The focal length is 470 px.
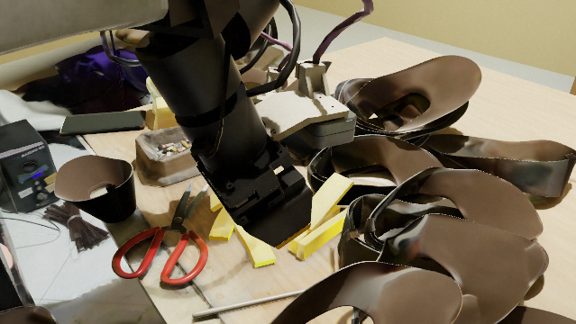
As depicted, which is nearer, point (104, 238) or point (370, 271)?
point (370, 271)

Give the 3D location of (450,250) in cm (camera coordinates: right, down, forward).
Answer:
(19.1, 10.4, 55.8)

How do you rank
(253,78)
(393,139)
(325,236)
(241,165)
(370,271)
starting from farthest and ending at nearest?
(253,78), (393,139), (325,236), (370,271), (241,165)

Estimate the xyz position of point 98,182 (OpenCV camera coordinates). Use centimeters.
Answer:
(-31.7, 3.4, 79.3)

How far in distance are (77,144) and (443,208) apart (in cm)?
170.2

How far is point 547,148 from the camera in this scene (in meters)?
0.79

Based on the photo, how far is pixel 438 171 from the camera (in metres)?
0.66

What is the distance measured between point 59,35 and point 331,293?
397 millimetres

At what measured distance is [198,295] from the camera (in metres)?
0.60

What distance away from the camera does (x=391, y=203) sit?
688 millimetres

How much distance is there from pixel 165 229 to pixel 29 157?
44.67 inches

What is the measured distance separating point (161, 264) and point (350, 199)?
287 mm

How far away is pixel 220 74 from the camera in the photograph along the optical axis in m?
0.31

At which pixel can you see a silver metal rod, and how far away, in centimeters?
(218, 309), 56.5 centimeters

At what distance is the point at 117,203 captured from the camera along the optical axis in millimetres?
688

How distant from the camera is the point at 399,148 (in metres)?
0.79

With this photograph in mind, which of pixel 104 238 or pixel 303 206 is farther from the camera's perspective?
pixel 104 238

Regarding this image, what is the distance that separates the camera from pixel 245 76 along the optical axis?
43.88 inches
